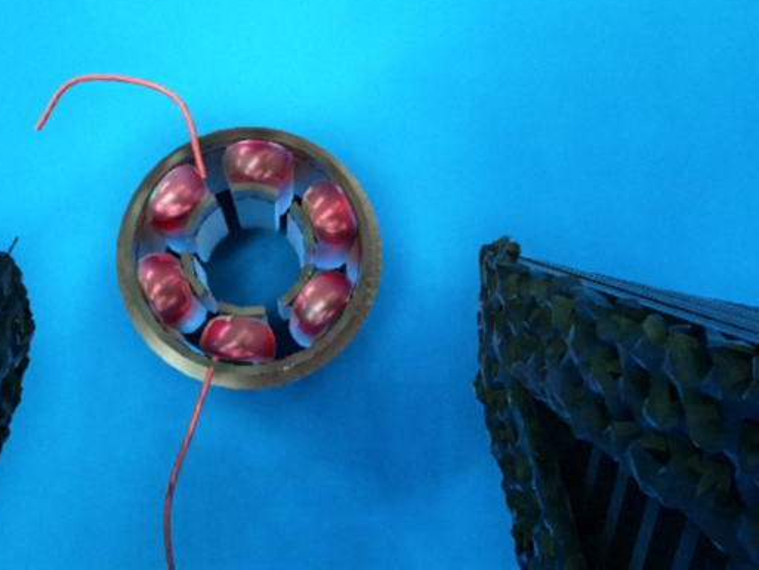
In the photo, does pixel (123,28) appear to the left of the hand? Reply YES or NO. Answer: YES
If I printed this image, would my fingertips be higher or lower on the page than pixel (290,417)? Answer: Higher.
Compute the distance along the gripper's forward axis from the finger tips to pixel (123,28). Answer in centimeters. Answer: About 4.8 centimeters.
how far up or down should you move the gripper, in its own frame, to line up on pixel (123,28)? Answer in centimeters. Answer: Up by 2.6 centimeters.
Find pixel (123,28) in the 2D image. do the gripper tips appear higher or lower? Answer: Lower.
